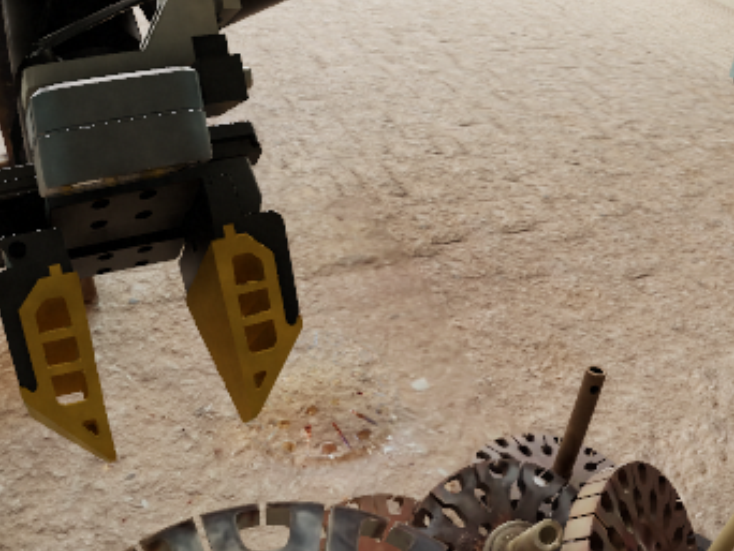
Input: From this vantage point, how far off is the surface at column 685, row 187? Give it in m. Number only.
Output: 0.981
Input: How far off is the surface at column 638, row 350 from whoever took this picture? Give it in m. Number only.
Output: 0.662
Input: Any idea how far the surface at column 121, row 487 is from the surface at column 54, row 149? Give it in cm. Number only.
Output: 39.9
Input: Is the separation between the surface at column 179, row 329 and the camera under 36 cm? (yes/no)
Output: no
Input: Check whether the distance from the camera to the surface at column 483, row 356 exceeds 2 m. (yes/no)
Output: no
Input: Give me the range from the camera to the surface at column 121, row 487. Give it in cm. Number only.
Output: 46.4
